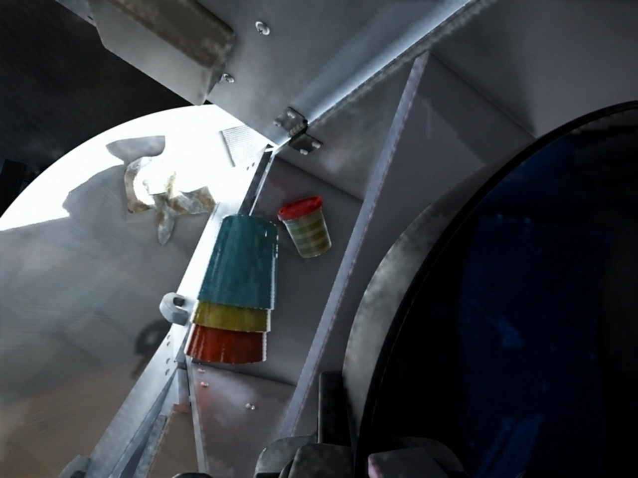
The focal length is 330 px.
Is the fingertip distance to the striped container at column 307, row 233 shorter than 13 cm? no
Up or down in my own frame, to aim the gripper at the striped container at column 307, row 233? up
